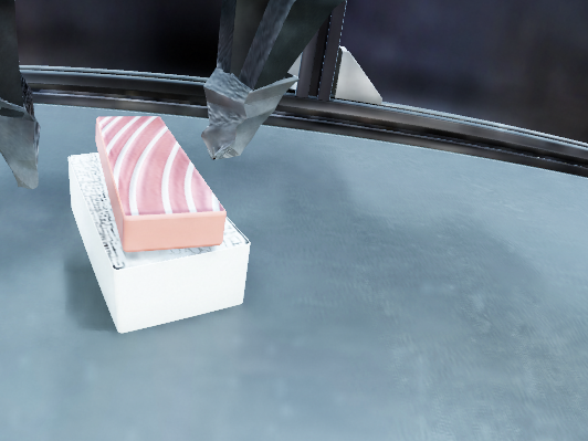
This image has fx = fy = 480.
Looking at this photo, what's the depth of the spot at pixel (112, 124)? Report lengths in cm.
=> 15.5
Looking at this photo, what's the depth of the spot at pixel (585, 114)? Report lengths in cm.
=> 29.9
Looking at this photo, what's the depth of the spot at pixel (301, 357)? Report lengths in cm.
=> 12.1
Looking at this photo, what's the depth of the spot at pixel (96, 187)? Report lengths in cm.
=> 13.9
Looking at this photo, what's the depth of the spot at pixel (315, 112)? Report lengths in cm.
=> 28.0
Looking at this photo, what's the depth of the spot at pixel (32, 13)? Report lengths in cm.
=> 25.2
